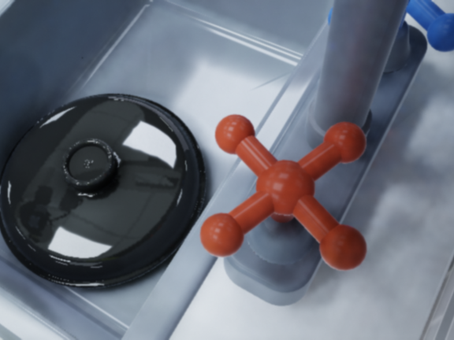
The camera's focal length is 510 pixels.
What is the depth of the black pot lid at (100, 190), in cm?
28.8
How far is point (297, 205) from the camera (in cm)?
14.9
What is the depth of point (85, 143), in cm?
28.1
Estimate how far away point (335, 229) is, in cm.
14.3
